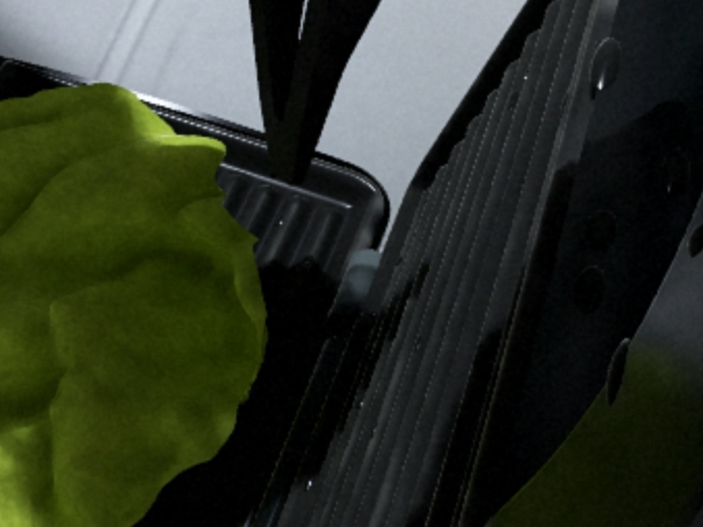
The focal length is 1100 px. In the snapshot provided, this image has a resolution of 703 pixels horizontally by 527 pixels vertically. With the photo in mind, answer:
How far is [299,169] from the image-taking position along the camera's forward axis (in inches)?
10.00

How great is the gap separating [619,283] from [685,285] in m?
0.044

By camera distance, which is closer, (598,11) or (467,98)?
(598,11)

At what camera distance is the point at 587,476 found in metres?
0.105

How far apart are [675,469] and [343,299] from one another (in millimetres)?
220

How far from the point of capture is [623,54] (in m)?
0.181

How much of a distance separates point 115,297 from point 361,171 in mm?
117

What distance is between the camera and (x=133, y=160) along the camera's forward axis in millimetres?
282

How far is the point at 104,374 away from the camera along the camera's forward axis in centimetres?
23.8

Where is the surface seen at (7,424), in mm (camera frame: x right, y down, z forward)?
(-77, 36, 241)

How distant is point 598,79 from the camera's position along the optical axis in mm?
176

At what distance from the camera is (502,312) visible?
0.176 m

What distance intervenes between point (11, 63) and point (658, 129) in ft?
0.792

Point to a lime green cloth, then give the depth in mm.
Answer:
[15,440], 233 mm

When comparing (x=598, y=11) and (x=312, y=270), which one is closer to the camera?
(x=598, y=11)

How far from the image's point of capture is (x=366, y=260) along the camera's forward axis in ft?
1.038

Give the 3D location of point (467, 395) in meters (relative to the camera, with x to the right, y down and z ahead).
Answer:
(0.017, 0.019, 0.167)
